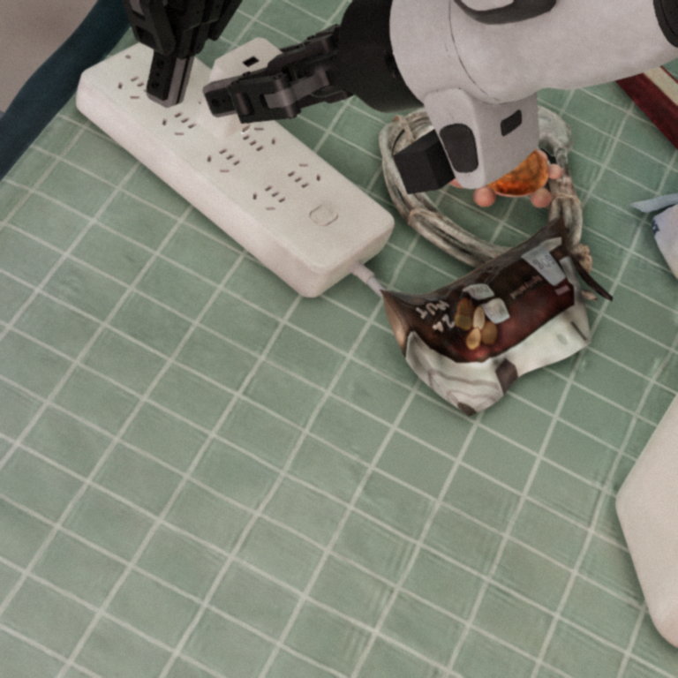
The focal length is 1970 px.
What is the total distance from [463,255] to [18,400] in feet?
1.162

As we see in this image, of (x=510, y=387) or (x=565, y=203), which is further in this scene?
(x=565, y=203)

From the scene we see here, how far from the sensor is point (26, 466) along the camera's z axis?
1147 millimetres

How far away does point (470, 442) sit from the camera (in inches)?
49.99

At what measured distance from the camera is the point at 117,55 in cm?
136.7

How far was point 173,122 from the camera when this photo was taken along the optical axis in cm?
133.8

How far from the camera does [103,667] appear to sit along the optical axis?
1.073 metres

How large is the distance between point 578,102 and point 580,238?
158mm

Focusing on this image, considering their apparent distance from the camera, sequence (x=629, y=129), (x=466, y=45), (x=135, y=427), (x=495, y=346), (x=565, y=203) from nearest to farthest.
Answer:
(x=466, y=45), (x=135, y=427), (x=495, y=346), (x=565, y=203), (x=629, y=129)

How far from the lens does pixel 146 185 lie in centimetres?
133.5

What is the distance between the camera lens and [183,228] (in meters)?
1.319

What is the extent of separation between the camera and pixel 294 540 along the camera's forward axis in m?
1.172

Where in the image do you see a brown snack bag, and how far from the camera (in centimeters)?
[509,336], 131.3 centimeters

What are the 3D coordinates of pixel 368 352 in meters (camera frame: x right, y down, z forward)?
(0.019, 0.009, 1.295)

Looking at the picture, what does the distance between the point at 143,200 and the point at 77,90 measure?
111mm

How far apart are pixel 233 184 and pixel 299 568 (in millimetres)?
290

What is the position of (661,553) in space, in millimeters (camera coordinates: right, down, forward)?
(197, 131, 1203)

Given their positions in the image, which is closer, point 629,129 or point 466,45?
point 466,45
